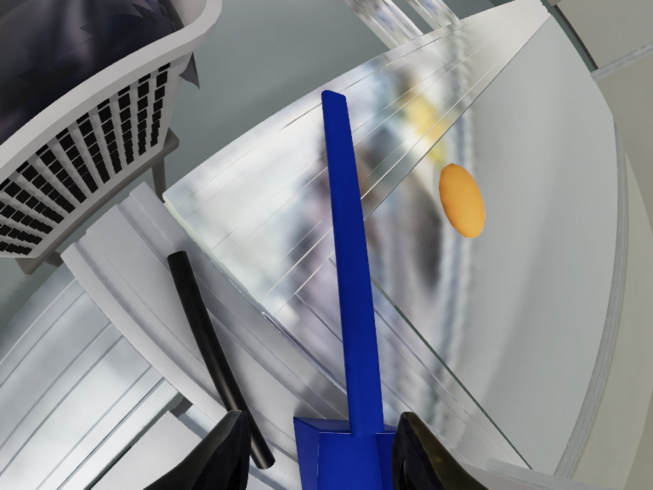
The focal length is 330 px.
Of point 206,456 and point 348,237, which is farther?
point 348,237

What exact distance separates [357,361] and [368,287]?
3.8 cm

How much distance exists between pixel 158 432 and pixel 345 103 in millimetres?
226

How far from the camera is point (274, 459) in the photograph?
0.142 metres

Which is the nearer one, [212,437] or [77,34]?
[212,437]

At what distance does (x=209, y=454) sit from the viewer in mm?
63

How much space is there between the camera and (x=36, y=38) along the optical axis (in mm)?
123

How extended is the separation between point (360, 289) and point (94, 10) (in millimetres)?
253

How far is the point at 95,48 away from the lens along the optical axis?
0.510 feet

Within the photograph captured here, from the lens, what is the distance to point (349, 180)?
0.601 ft

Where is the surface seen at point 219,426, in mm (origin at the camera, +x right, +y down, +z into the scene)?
(-30, 50, 77)

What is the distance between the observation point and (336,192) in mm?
176

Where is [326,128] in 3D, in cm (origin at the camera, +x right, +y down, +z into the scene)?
(0.0, -7.2, 19.3)

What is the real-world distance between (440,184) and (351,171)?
3.13 inches

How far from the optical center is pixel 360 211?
0.179m

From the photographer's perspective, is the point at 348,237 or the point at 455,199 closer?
the point at 348,237

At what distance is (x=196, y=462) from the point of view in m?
0.059
